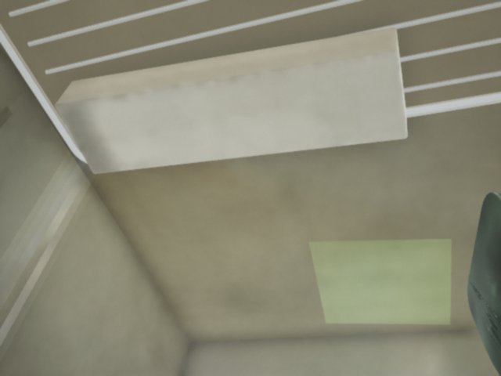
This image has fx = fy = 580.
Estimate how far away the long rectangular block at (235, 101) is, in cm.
16.3
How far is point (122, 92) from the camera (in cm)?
16.0
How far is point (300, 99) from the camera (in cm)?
15.0
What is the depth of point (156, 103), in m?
0.159
